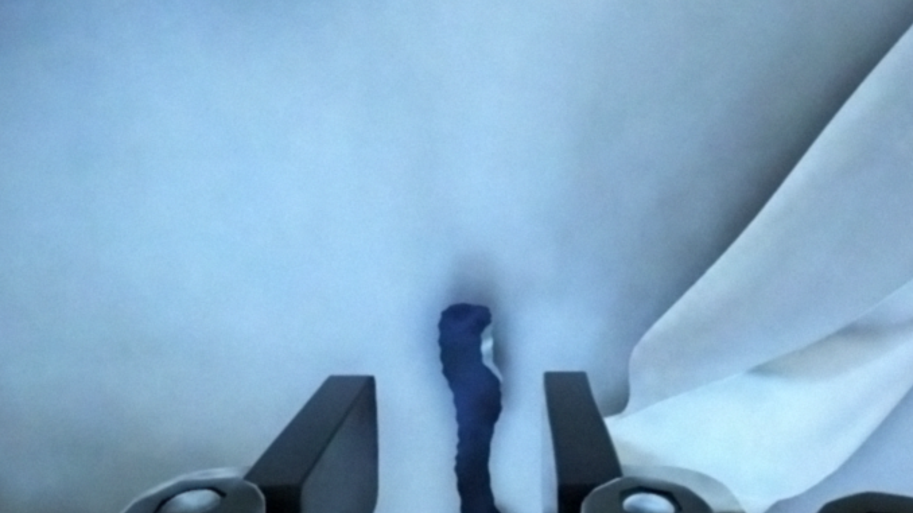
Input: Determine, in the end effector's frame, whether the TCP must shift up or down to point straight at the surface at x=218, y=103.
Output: up
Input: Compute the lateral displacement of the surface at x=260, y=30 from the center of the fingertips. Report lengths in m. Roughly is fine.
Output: left: 0.04 m
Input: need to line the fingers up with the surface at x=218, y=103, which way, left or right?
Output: left
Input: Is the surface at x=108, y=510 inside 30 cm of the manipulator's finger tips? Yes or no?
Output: yes
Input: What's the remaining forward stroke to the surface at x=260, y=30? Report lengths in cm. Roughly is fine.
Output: 3 cm
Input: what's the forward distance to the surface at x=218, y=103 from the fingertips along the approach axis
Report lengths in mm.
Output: 34 mm
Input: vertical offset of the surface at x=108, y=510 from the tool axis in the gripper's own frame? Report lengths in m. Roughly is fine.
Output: down: 0.04 m
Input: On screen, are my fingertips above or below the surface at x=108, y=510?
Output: above
